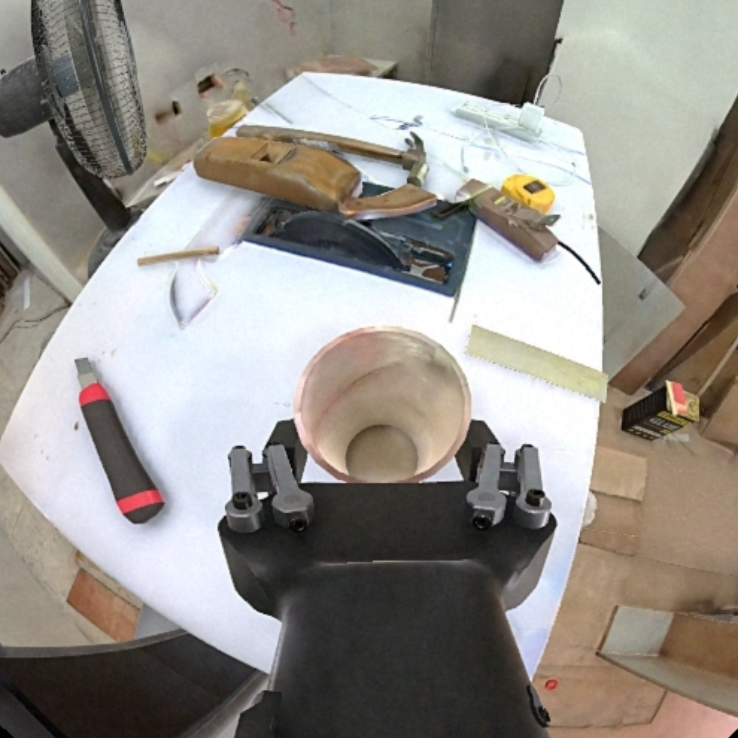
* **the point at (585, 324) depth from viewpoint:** 34 centimetres.
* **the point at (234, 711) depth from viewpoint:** 32 centimetres.
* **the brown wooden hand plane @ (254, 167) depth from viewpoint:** 37 centimetres.
